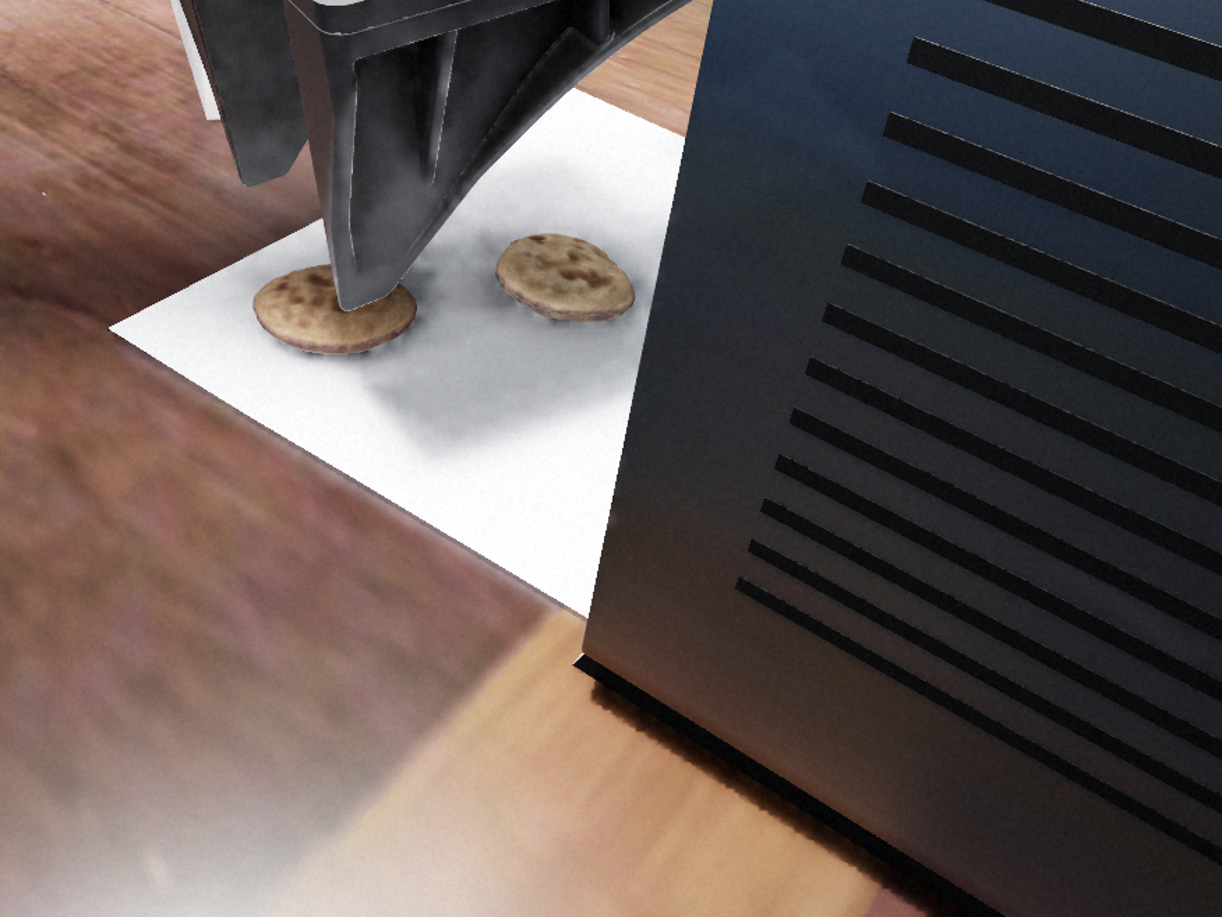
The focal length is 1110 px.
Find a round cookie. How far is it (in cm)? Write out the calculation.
Pixel: (565, 278)
Endpoints: (496, 263), (634, 292)
Size in pixels = sqrt((634 - 496)^2 + (292 - 263)^2) = 141 px
Physical size: about 4.0 cm
Distance from the camera = focal length * physical size / size in pixels = 1110 * 4.0 / 141 = 31.5 cm
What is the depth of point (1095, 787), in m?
0.160
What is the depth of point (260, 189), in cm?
34.4
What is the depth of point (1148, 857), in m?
0.161
